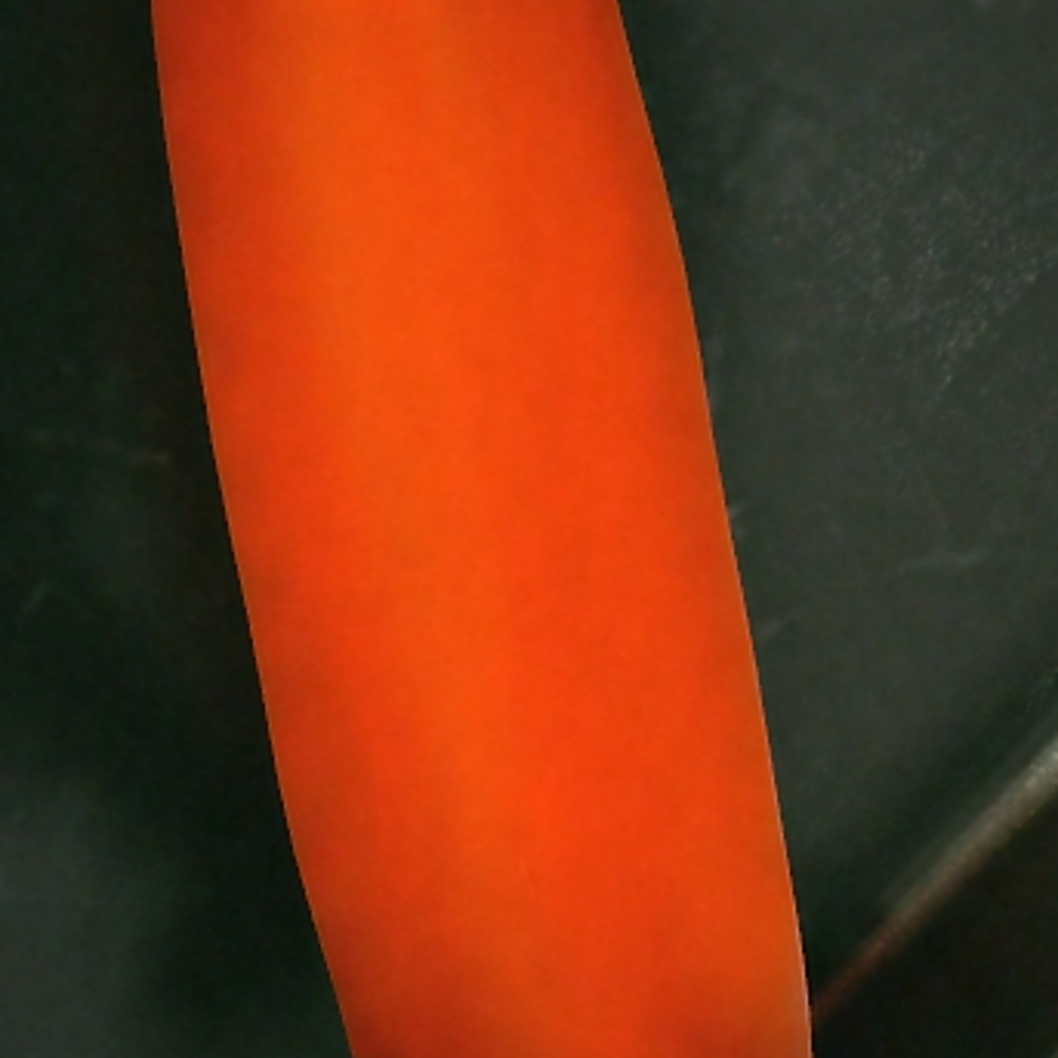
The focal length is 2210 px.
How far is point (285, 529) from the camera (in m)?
0.145
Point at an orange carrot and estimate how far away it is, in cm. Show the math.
Location: (569, 587)
Opposite edges: (256, 654), (736, 568)
Apparent span = sqrt((736 - 256)^2 + (654 - 568)^2) = 488 px
Physical span ≈ 3.4 cm
Distance from the camera = focal length * physical span / apparent span = 2210 * 3.4 / 488 = 15.4 cm
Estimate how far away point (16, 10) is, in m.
0.153
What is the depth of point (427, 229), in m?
0.134
